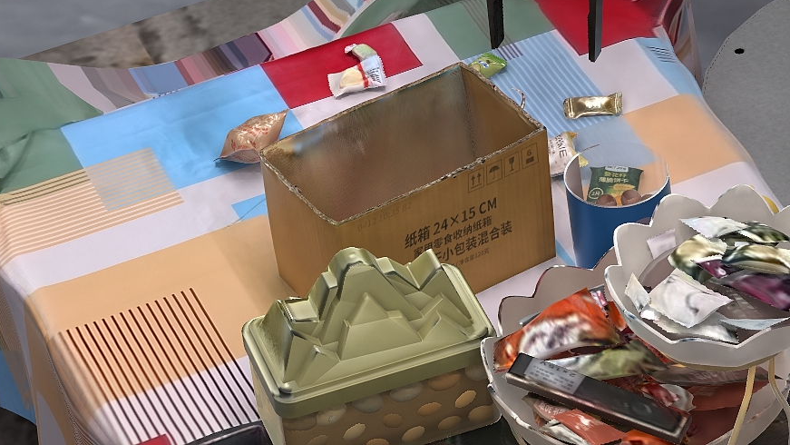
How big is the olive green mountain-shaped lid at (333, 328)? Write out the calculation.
Actual size ≈ 21.7 cm
Endpoints: (247, 355), (470, 288)
Apparent size = sqrt((470 - 247)^2 + (355 - 288)^2) = 233 px
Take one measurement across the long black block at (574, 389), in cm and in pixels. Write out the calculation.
Actual size ≈ 17.0 cm
Endpoints: (510, 366), (687, 430)
Apparent size = sqrt((687 - 510)^2 + (430 - 366)^2) = 188 px
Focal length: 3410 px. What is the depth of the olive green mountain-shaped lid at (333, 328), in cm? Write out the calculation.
Distance from the camera = focal length * actual size / apparent size = 3410 * 21.7 / 233 = 317.6 cm
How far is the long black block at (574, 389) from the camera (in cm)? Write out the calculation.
Distance from the camera = focal length * actual size / apparent size = 3410 * 17.0 / 188 = 308.4 cm
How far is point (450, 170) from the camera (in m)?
3.43
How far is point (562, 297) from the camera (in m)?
3.17
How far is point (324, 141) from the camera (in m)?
3.33
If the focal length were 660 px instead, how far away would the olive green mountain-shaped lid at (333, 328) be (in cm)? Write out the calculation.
Distance from the camera = focal length * actual size / apparent size = 660 * 21.7 / 233 = 61.5 cm
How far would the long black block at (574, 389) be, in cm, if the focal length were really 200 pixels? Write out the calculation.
Distance from the camera = focal length * actual size / apparent size = 200 * 17.0 / 188 = 18.1 cm
